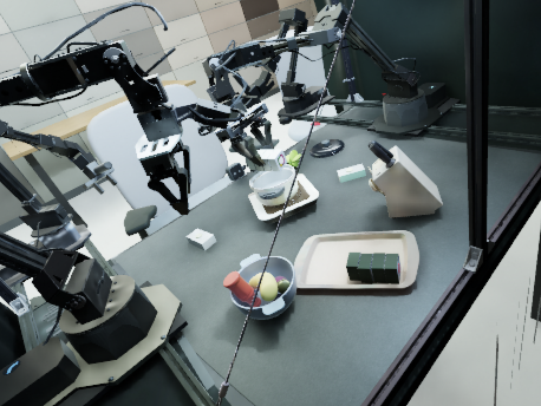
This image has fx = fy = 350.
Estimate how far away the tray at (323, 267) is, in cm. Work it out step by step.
True size: about 23.4 cm
Edges: (295, 259), (419, 259)
Size in the image = 419 - 295 = 124 px
Distance from the camera = focal length * true size / size in the image = 350 * 23.4 / 124 = 66.0 cm
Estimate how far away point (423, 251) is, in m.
0.637
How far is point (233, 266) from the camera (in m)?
0.742
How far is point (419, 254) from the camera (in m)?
0.634
